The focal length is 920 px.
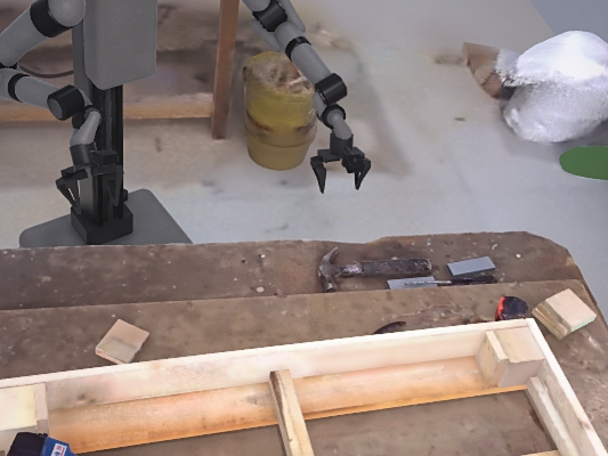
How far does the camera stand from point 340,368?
1.739 m

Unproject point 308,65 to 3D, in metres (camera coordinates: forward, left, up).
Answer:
(2.178, -0.011, 0.386)

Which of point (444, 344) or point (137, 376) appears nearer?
point (137, 376)

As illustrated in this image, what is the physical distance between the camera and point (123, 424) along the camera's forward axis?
159.8 centimetres

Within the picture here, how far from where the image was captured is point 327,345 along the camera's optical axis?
5.515 ft

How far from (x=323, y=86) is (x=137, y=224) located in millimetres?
1047

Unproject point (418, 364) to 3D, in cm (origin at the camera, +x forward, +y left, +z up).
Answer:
(178.6, -22.2, -26.5)

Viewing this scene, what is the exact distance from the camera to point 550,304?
6.345ft

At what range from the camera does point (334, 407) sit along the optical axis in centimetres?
168.6

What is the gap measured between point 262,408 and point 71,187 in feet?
2.149

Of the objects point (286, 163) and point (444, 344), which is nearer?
point (444, 344)

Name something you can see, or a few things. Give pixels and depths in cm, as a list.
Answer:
- grey rectangular block (479,262): 208.4 cm
- pale wooden block (124,344): 175.2 cm

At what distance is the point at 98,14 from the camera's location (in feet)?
7.041

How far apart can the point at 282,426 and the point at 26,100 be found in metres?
0.960

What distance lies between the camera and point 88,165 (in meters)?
1.975

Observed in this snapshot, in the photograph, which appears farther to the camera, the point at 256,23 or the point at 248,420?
the point at 256,23

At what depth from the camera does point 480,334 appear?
69.84 inches

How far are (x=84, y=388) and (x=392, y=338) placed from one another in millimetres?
567
